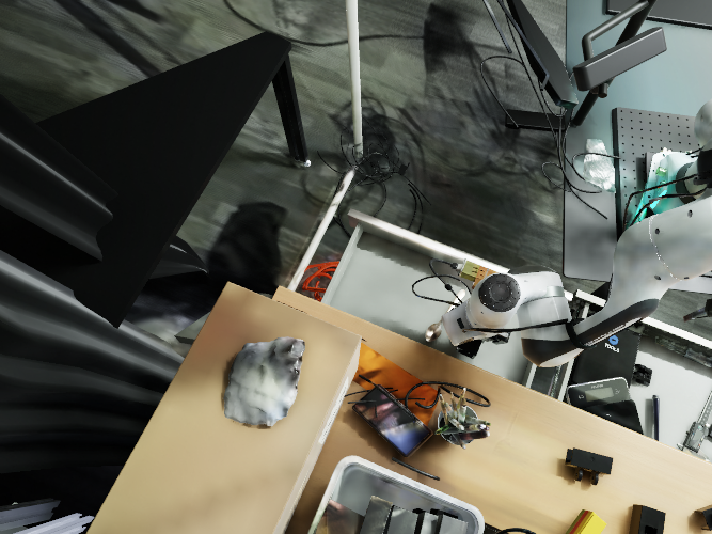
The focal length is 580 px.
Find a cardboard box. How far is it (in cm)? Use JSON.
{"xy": [231, 408], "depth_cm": 83.0}
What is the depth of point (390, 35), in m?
2.654
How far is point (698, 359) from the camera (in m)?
1.357
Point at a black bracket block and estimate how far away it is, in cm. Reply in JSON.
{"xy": [647, 528], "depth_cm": 109.4}
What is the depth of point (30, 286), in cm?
104.6
